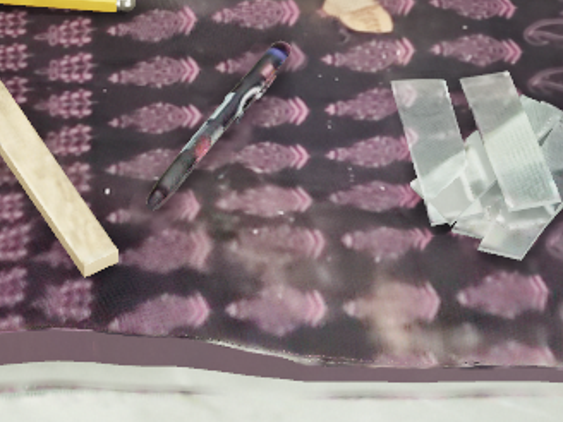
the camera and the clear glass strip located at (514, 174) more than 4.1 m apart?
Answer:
No.
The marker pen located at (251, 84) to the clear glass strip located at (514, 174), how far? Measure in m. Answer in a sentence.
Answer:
The direct distance between the marker pen located at (251, 84) and the clear glass strip located at (514, 174) works out to 0.14 m.
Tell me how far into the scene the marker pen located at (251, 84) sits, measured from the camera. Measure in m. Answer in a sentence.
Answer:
The distance between the lens and the marker pen located at (251, 84) is 2.03 m.
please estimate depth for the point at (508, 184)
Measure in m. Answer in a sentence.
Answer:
Measured from the camera, the point at (508, 184) is 2.00 m away.
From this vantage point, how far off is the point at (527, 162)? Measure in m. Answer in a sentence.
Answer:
Seen from the camera, the point at (527, 162) lies at a depth of 2.01 m.
